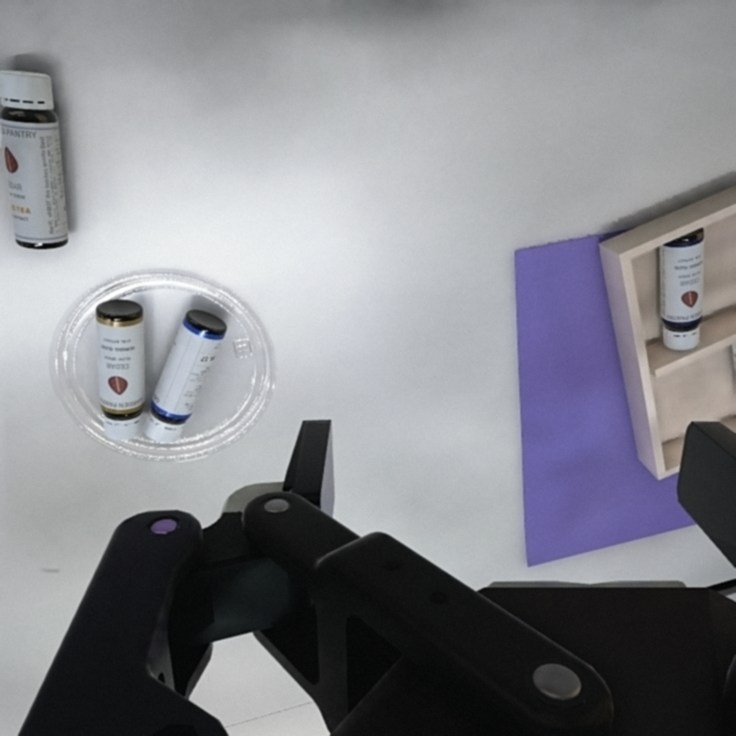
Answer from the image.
Looking at this photo, what's the depth of the purple sheet at (576, 461)?
Answer:
468 mm
The spot at pixel (451, 449) and the white cylindrical container at (20, 136): which of them is farther from the lens?
Answer:
The spot at pixel (451, 449)
What's the depth of the spot at pixel (44, 360) in this frame?
Answer:
360 mm
What's the 3D distance the purple sheet at (576, 461) to the spot at pixel (424, 55)?
Answer:
293 mm
